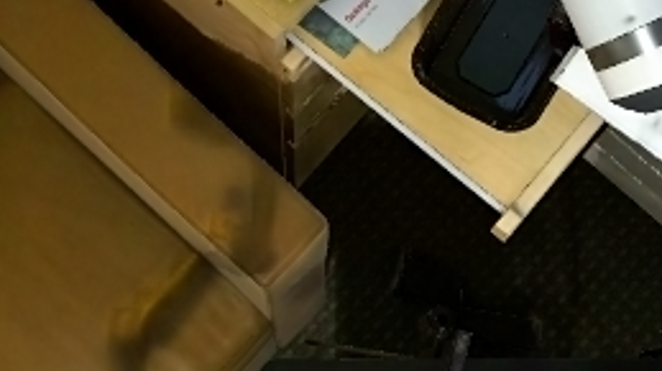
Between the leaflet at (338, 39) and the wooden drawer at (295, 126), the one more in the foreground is the leaflet.
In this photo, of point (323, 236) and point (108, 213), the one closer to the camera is point (323, 236).
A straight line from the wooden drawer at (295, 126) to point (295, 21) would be 0.28 m long.
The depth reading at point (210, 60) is 1.47 m.
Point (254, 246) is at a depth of 1.16 m.
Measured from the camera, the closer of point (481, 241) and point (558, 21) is point (558, 21).
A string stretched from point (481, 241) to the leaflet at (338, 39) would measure 0.76 m.
